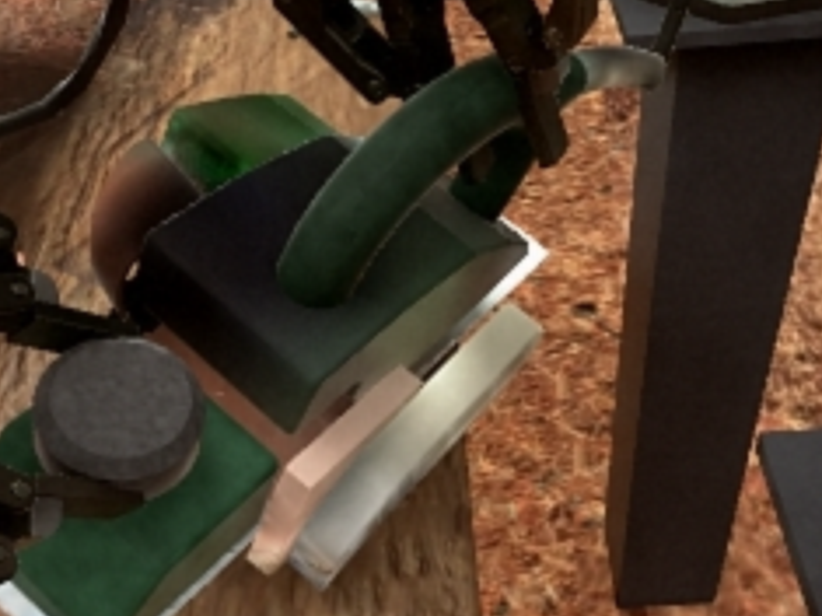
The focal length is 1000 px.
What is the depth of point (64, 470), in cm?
31.2
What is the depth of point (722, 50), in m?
0.78
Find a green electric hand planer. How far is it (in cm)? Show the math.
Location: (327, 414)
Edges: (6, 612), (503, 63)
Span in the image = sqrt((503 - 6)**2 + (612 - 63)**2) = 741 px
Real span ~ 27.5 cm
Depth = focal length * real span / span in the image = 1000 * 27.5 / 741 = 37.1 cm
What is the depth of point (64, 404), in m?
0.31
